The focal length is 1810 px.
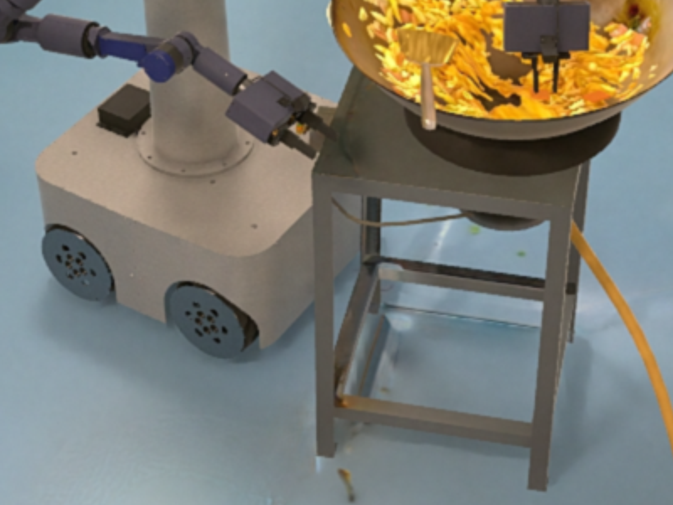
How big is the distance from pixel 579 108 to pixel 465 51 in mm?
267

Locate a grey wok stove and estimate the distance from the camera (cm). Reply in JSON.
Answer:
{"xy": [557, 165], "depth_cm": 316.0}

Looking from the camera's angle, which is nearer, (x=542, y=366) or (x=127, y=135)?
(x=542, y=366)

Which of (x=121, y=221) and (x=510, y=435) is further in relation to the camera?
(x=121, y=221)

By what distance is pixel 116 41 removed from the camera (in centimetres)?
303.9

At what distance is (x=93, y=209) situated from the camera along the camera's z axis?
3723 mm

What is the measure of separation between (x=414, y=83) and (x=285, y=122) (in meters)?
0.309

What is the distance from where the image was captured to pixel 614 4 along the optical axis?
332.5 centimetres

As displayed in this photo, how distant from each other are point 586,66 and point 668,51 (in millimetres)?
162

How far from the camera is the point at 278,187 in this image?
147.09 inches

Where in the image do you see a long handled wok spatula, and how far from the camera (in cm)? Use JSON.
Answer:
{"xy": [438, 46], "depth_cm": 325.5}

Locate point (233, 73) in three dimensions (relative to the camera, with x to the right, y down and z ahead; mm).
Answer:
(-172, -298, 3006)

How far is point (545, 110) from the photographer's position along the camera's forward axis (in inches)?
124.45

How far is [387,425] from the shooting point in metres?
3.517

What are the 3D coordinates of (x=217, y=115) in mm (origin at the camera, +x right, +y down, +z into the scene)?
(-245, -283, 3727)

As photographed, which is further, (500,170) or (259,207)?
(259,207)

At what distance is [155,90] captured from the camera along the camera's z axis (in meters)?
3.703

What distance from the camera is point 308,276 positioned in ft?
12.465

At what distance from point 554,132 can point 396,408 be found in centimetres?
75.4
